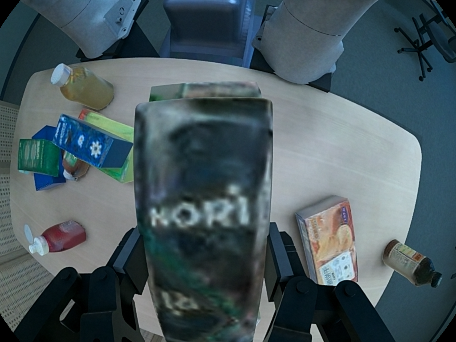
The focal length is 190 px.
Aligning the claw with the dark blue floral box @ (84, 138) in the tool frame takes 18.8 centimetres left and 3.4 centimetres up.
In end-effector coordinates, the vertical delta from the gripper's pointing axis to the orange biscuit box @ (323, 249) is 16.7 centimetres down.
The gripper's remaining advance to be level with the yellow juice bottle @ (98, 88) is 24.9 centimetres.
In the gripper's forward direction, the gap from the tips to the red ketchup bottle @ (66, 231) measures 13.7 centimetres.
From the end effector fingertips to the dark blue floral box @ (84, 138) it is 23.0 centimetres.
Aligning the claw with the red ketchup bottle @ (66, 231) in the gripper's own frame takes 35.1 centimetres left and 16.6 centimetres down.
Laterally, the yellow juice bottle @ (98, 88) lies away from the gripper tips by 24.7 centimetres left.
